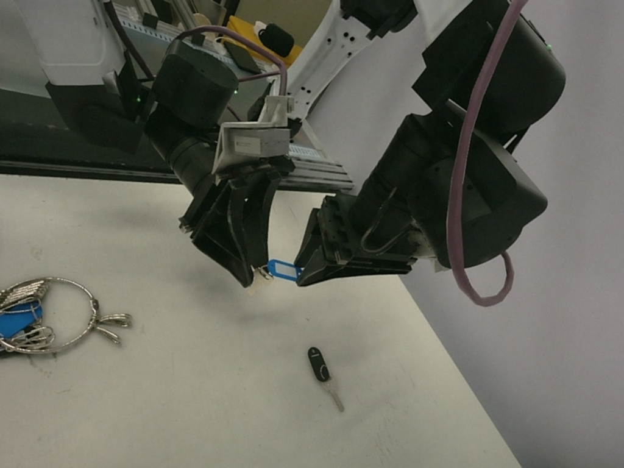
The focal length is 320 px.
[request] The loose key at 320,367 vs the silver keyring at 14,297: how much deeper into the scene is the first?
[reply] How much farther the loose key at 320,367 is than the silver keyring at 14,297 from the camera: 0.144 meters.
[request] The spot at pixel 489,347 vs the spot at pixel 83,337: how much deeper into the scene is the first?
[reply] How much farther the spot at pixel 489,347 is than the spot at pixel 83,337 from the camera: 0.331 meters.
[request] The spot at pixel 443,417 vs the spot at pixel 518,180: how much deeper into the scene is the first?
[reply] How much farther the spot at pixel 443,417 is than the spot at pixel 518,180 from the camera: 0.350 meters.
[request] The spot at pixel 297,379 vs the spot at pixel 222,183: how much deeper into the scene is the first?
[reply] How much farther the spot at pixel 297,379 is than the spot at pixel 222,183 from the camera: 0.116 meters.
[request] The black slab at 240,53 vs the spot at pixel 518,95: how much deeper into the scene is the first?
[reply] How much farther the black slab at 240,53 is than the spot at pixel 518,95 from the camera: 0.769 meters.
